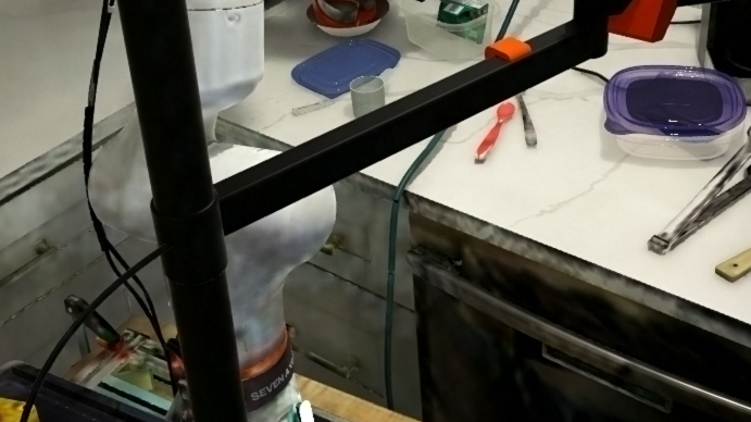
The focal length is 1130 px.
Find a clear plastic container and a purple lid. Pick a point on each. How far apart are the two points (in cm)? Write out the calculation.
Clear plastic container: pixel (705, 145), depth ~ 136.0 cm
Purple lid: pixel (642, 113), depth ~ 141.4 cm
Offset across the image ~ 7.3 cm
Depth offset = 141.4 - 136.0 = 5.4 cm
Total distance = sqrt(offset across the image**2 + depth offset**2) = sqrt(7.3**2 + 5.4**2) = 9.1 cm
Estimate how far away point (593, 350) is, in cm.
127.2
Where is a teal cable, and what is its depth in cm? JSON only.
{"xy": [390, 401], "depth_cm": 150.0}
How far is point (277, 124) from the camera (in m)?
1.57
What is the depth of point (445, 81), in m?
0.68
